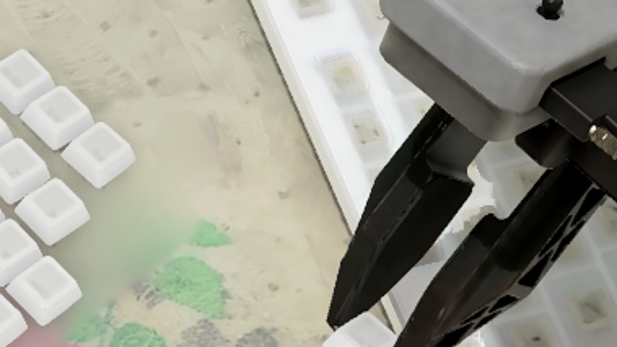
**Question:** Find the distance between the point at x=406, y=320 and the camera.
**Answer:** 41.6 in.

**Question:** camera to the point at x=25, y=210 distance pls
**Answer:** 42.9 in.

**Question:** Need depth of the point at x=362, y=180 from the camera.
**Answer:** 42.5 in.

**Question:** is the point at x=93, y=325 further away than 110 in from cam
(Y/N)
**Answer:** N.

